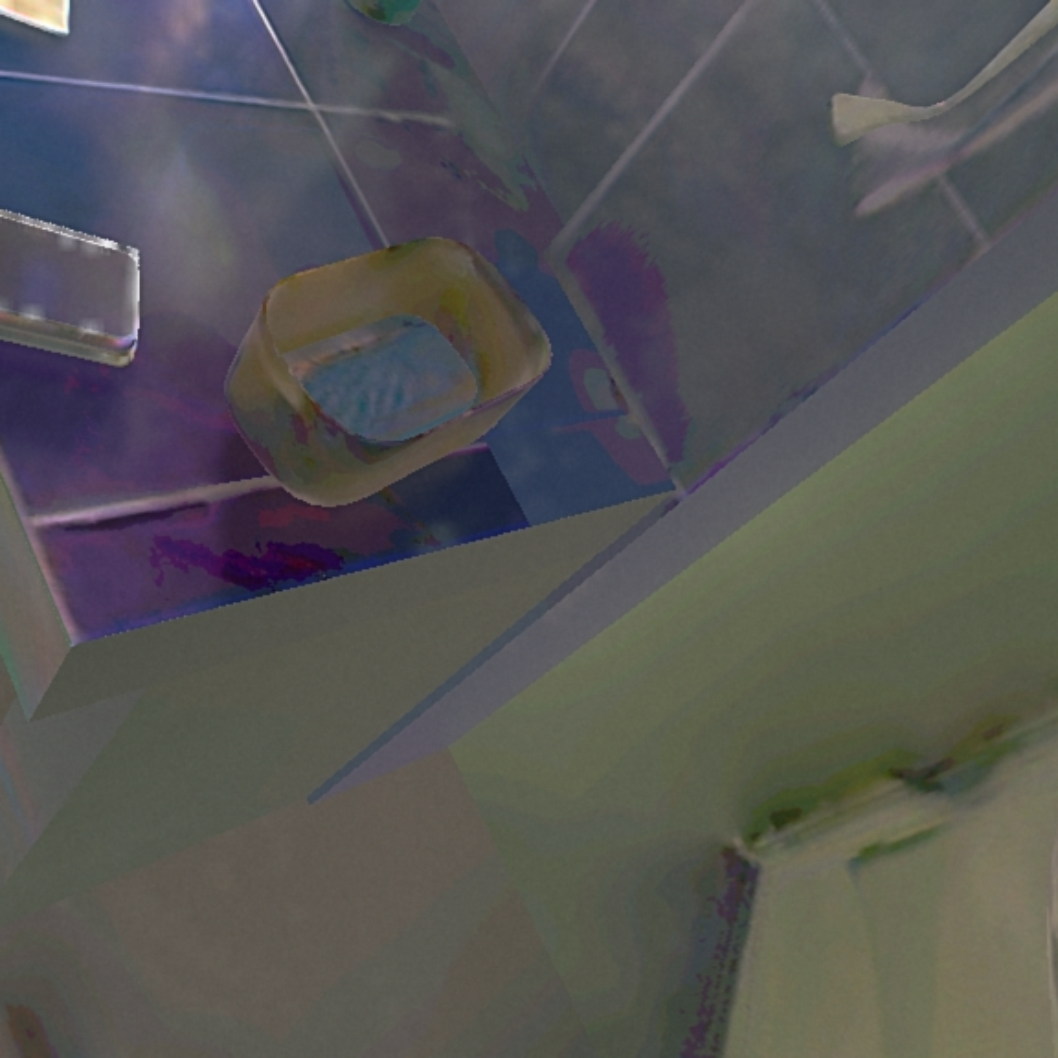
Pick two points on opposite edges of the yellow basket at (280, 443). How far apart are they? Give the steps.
Physical span ≈ 12.7 cm
Opposite edges: (330, 264), (433, 462)
Span in the image = √((433 - 330)² + (462 - 264)²) = 223 px
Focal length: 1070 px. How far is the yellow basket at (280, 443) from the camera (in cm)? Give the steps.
Distance from the camera = focal length × physical span / span in the image = 1070 × 12.7 / 223 = 60.9 cm
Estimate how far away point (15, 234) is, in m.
0.575
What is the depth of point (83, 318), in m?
0.568
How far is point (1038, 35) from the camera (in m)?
0.572
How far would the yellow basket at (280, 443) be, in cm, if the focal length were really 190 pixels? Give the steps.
Distance from the camera = focal length × physical span / span in the image = 190 × 12.7 / 223 = 10.8 cm
